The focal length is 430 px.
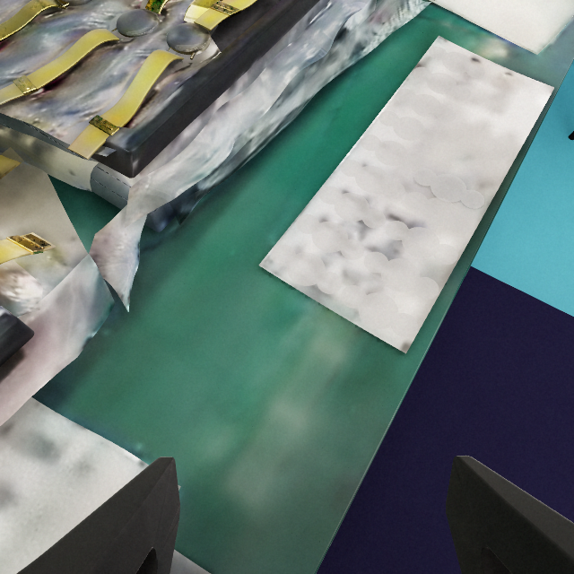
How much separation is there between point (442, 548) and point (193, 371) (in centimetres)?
87.6

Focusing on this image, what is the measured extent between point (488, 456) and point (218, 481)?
3.014 feet

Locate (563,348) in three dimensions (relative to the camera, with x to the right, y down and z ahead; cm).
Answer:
(74.9, 16.6, 115.6)

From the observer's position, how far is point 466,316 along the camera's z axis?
1.195 meters

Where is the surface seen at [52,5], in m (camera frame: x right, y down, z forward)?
(-0.214, -0.257, 0.390)

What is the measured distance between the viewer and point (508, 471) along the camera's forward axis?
1.019m

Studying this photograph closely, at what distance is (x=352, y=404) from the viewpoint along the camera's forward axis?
14.33 inches

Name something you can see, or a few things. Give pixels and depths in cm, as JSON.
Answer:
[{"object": "clear plastic bag", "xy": [280, 81], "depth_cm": 41.2}]

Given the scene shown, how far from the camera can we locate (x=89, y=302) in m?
0.347

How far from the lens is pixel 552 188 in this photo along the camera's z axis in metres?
1.403

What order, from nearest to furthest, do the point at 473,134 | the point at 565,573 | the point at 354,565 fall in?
the point at 565,573
the point at 473,134
the point at 354,565

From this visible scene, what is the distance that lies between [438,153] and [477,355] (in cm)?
81.4

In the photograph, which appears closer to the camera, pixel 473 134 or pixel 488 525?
pixel 488 525

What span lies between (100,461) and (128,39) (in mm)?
360

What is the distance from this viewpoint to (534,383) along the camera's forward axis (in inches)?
43.81

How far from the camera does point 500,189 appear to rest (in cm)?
46.7

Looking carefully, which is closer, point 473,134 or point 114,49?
point 114,49

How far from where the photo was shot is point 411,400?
42.95 inches
